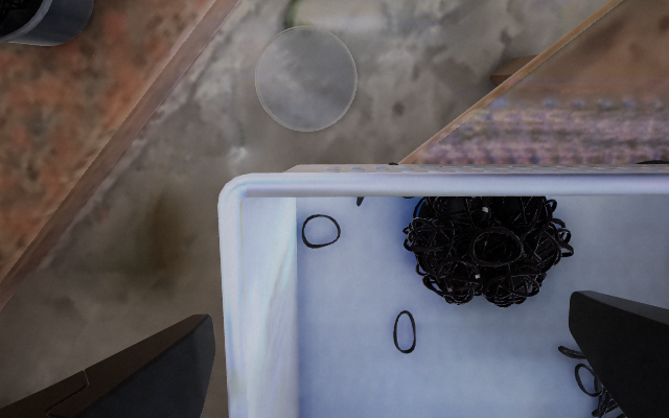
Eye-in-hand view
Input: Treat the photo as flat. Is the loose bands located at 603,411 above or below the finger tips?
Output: The loose bands located at 603,411 appears below the finger tips in the photo.
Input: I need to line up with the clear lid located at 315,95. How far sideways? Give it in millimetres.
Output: 24 mm left.
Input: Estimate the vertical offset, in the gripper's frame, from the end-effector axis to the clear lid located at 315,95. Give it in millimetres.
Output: Move the gripper 57 mm up.
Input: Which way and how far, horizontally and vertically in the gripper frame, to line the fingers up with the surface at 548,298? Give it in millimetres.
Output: It's 101 mm right and 49 mm down.
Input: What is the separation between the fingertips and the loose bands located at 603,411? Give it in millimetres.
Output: It measures 211 mm.
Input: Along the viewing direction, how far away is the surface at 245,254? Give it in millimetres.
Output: Its depth is about 129 mm.
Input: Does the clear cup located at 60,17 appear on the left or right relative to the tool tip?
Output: Easy: left.
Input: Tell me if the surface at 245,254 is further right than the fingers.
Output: no
